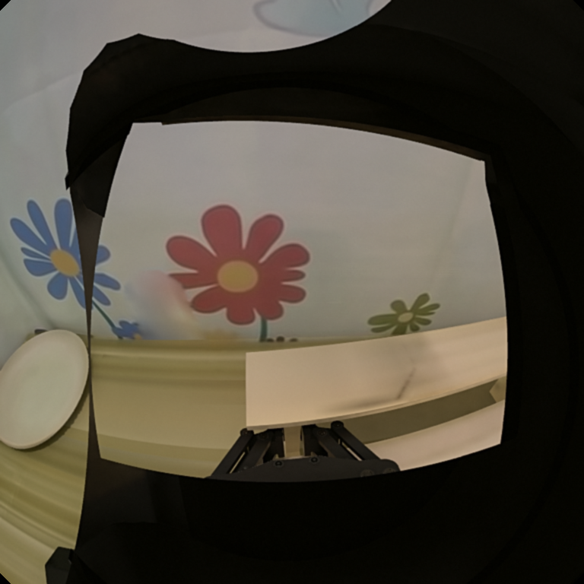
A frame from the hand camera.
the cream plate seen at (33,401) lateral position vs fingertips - Left: 360 mm.
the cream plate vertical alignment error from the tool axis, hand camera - Down: 102 mm.
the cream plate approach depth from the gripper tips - 87 mm.
